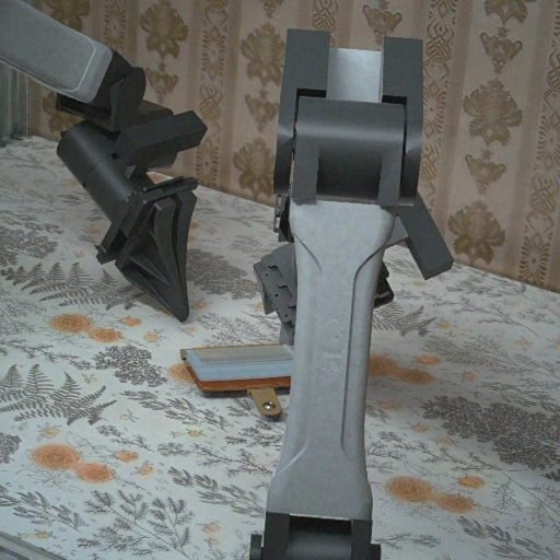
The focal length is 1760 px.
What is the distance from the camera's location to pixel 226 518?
4.544 feet

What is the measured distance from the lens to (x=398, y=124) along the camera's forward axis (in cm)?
108.9

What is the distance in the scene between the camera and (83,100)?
1.649 metres

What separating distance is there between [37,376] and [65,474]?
0.557ft

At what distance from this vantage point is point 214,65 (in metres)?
2.022

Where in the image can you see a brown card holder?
[241,363]

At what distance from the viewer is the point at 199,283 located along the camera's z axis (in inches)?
70.18

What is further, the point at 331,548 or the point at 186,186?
the point at 186,186

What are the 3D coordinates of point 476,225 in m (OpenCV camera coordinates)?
(0.212, -0.058, 1.901)

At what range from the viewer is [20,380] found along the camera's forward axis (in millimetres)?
1569

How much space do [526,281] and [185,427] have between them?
0.525 meters

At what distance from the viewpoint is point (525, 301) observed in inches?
70.90

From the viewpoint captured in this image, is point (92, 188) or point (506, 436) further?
point (92, 188)

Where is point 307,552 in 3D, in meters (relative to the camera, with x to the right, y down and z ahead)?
(0.017, 0.167, 1.082)

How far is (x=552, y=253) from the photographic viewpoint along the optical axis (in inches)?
73.30

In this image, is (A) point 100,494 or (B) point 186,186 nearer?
(A) point 100,494

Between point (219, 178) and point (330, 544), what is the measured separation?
1.028 m

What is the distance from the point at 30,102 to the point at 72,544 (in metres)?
0.962
